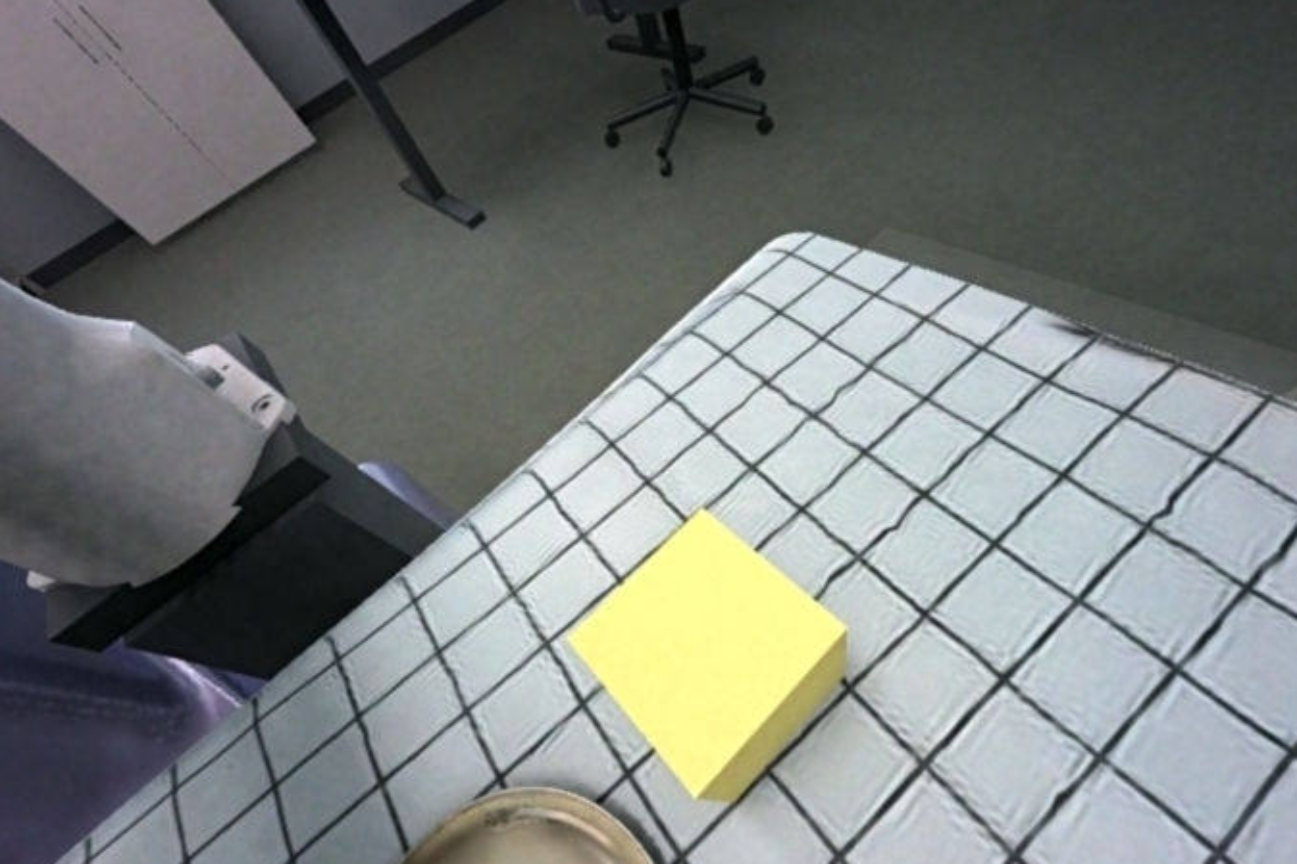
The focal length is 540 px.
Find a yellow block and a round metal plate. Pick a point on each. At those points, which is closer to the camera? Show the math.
Yellow block: pixel (680, 662), depth ≈ 17.9 cm
Round metal plate: pixel (510, 857), depth ≈ 22.2 cm
Comparison: 17.9 < 22.2
Answer: yellow block
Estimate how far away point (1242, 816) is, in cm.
17.8
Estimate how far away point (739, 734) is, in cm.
16.4
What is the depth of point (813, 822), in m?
0.205
